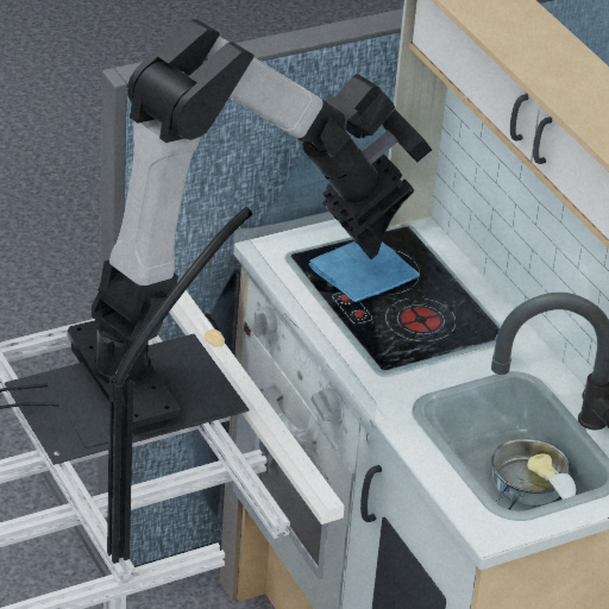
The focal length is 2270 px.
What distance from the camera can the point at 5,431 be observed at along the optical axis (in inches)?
145.07

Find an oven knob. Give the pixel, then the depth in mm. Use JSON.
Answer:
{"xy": [330, 405], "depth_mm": 2870}

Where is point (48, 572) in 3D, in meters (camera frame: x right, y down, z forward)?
(-0.388, 0.406, 3.434)

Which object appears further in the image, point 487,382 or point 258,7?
point 258,7

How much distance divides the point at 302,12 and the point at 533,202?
6.667 feet

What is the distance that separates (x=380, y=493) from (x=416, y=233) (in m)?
0.42

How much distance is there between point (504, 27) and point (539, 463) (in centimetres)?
53.7

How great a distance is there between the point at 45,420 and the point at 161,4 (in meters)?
2.21

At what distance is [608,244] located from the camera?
8.532 ft

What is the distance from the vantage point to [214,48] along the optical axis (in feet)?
8.61

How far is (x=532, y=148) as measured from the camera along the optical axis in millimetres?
2707

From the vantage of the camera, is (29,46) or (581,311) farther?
(29,46)

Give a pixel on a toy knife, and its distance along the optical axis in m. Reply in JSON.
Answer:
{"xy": [534, 464], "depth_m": 2.798}

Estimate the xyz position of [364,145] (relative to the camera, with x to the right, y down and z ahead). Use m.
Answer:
(0.084, -0.221, 3.164)

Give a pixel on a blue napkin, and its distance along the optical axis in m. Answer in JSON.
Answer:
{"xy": [387, 268], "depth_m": 3.005}

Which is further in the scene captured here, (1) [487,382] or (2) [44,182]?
(2) [44,182]

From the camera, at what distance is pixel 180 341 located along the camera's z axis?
112.68 inches

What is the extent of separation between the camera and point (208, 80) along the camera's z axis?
2558 millimetres

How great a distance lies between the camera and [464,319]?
294.0 centimetres

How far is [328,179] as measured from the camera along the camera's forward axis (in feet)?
9.41

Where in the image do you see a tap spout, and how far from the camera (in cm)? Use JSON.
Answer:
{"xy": [548, 302], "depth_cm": 268.0}
